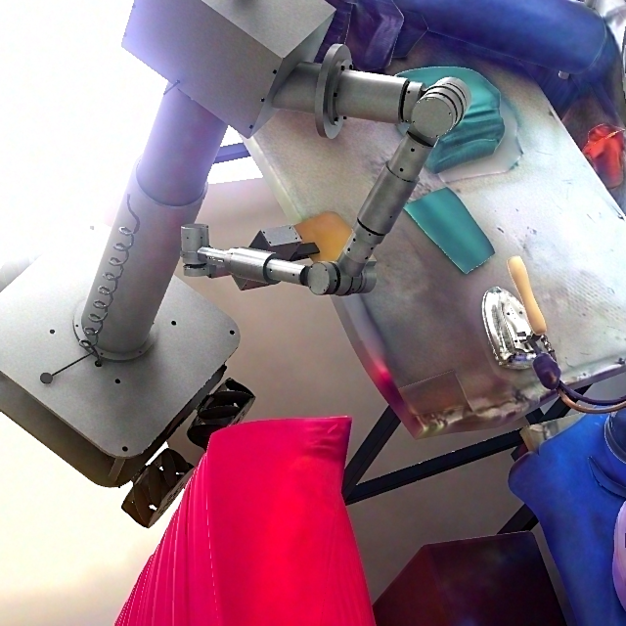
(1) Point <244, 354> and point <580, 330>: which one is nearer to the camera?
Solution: Point <580, 330>.
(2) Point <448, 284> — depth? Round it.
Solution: 3.3 metres.
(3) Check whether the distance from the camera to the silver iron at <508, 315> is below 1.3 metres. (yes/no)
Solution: No.
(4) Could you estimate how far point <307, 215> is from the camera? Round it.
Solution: 3.3 metres.
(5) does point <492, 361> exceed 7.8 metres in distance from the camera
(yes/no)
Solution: No.
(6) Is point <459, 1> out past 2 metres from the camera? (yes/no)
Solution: Yes.
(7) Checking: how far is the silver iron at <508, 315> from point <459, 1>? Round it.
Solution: 0.8 metres.
